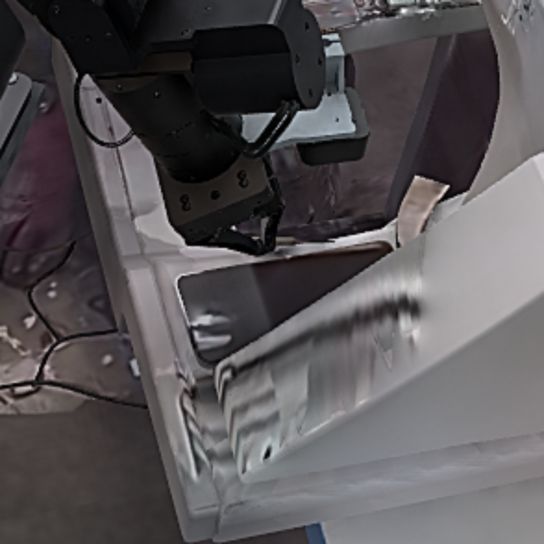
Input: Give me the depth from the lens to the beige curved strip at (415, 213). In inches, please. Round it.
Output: 46
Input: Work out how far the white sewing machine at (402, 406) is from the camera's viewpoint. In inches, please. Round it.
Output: 39
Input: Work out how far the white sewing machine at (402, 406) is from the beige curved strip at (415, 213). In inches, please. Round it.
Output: 8
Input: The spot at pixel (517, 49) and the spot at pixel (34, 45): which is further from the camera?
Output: spot at pixel (34, 45)
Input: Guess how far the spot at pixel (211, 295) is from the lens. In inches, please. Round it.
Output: 43
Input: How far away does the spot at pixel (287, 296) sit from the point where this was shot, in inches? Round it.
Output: 43
